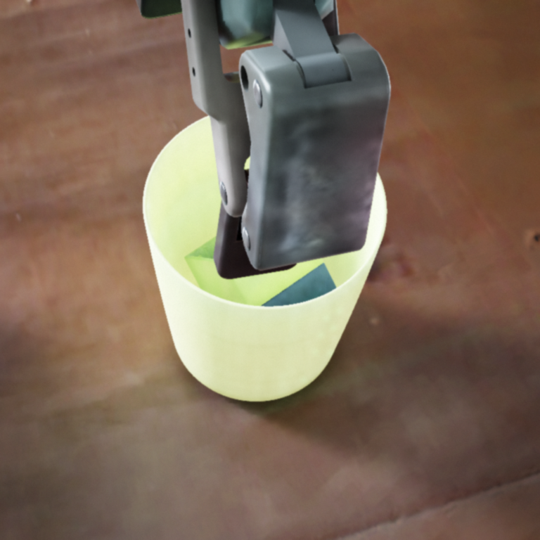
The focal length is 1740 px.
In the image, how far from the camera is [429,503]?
0.587 m

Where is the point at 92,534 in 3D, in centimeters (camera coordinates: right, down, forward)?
(-5.9, 8.7, 57.5)

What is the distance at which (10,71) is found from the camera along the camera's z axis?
67.1cm

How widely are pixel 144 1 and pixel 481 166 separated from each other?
0.203 meters

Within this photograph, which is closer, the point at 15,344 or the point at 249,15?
the point at 249,15

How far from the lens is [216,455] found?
59.2cm

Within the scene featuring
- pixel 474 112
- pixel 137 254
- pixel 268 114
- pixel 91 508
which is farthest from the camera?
pixel 474 112

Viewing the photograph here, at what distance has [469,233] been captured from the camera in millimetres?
643

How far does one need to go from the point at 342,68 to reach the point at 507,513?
10.21 inches

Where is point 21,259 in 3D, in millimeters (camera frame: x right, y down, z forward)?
(-90, -4, 628)

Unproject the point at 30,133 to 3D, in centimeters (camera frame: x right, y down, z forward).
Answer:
(-9.0, -5.2, 65.7)

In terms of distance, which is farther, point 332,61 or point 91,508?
point 91,508

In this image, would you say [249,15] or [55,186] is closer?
[249,15]

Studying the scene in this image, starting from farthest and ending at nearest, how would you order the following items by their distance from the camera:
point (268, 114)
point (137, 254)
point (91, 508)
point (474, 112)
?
point (474, 112), point (137, 254), point (91, 508), point (268, 114)

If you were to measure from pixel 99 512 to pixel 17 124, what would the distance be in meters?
0.162

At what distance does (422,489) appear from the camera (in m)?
0.589

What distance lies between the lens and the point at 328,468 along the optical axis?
59.1 centimetres

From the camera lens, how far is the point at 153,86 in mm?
671

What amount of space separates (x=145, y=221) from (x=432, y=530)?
0.144 m

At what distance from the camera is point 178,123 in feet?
2.174

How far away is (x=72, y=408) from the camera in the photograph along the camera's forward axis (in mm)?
598

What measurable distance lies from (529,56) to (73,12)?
7.11 inches
